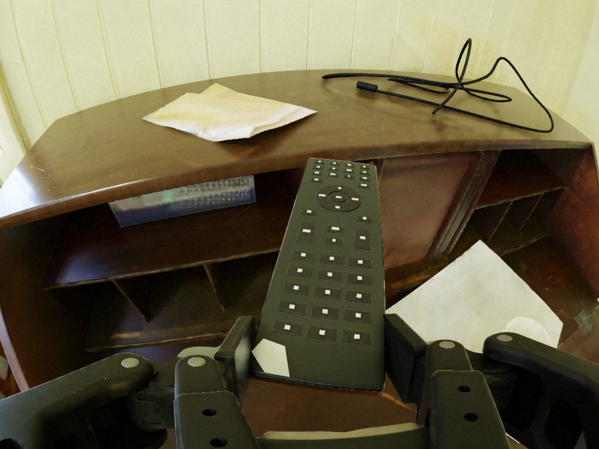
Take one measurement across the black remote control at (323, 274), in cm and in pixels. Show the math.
Actual span ≈ 5.0 cm
Edge pixels: (274, 269), (384, 281)
Span in the image = sqrt((384 - 274)^2 + (281 - 269)^2) = 111 px
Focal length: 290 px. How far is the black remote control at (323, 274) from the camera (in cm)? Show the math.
Depth = focal length * actual span / span in the image = 290 * 5.0 / 111 = 13.1 cm
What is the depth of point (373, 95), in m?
0.344
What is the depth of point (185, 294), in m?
0.397
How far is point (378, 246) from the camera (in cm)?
14.1
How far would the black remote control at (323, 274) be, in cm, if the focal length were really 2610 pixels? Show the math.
Depth = focal length * actual span / span in the image = 2610 * 5.0 / 111 = 117.6 cm
